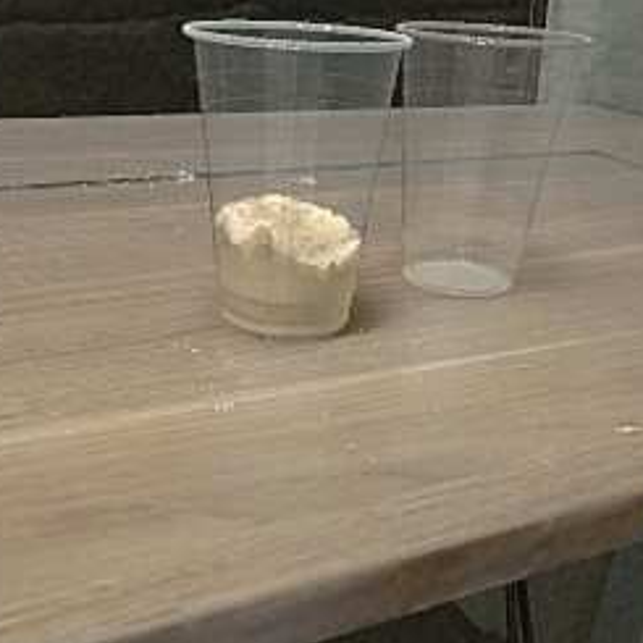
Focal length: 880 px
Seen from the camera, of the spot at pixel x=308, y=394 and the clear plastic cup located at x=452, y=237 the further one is the clear plastic cup located at x=452, y=237.
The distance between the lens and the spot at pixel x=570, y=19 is 121.1cm.
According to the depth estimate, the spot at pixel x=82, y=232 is 54.1cm from the camera.
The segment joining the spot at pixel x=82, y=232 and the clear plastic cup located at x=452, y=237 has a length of 22.5cm.
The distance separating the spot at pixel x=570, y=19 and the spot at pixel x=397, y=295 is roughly 87.1cm.
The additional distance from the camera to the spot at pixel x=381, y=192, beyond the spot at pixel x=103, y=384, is 33.0cm.
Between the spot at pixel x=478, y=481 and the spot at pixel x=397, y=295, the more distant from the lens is the spot at pixel x=397, y=295.
